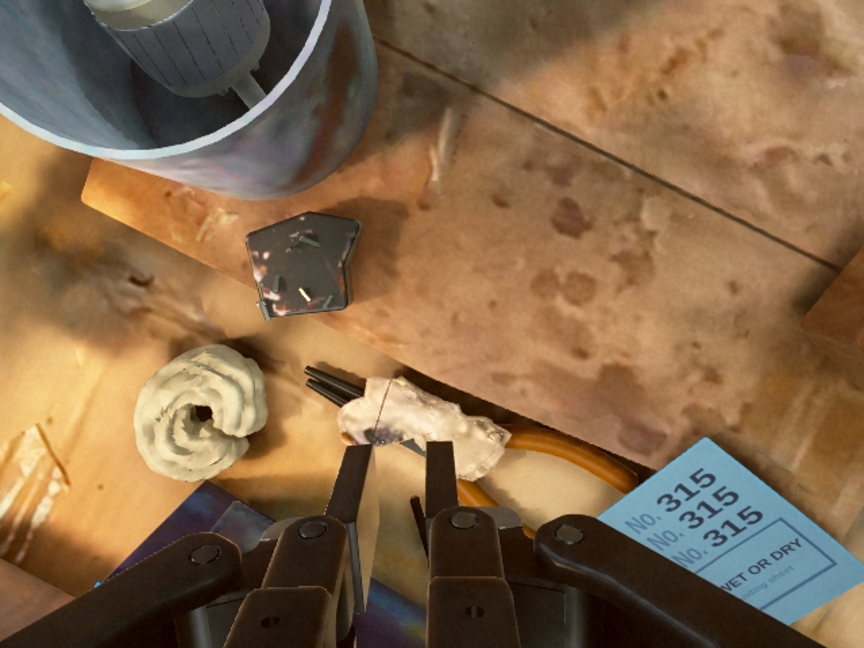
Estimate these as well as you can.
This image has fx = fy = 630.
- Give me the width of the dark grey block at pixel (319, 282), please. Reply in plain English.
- Around 3.8 centimetres, I'd say.
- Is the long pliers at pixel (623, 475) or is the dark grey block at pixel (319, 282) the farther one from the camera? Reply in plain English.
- The long pliers is the farther one.
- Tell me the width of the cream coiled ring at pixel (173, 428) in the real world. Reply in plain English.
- Something like 5.8 centimetres.
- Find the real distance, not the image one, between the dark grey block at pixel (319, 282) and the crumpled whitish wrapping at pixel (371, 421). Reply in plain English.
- About 6.9 centimetres, straight-line.
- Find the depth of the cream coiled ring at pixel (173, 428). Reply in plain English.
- I'd estimate 26.3 centimetres.
